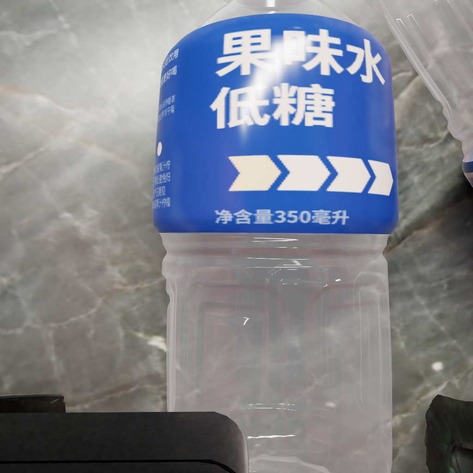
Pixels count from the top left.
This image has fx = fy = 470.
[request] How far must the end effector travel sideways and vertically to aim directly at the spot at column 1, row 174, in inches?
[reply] 3.3 in to the left / 2.7 in up
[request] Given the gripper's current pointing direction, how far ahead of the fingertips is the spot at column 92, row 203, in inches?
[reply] 1.7 in
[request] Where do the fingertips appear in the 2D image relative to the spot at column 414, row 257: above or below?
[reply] below
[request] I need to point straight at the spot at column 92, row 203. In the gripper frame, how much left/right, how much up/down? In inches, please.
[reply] 2.0 in to the left / 2.3 in up
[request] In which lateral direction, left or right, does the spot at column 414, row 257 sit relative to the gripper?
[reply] right
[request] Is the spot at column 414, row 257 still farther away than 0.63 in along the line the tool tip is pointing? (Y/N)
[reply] Y
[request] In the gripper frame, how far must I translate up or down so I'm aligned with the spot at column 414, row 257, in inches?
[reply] 1.6 in up
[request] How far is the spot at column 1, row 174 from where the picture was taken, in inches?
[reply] 6.4 in
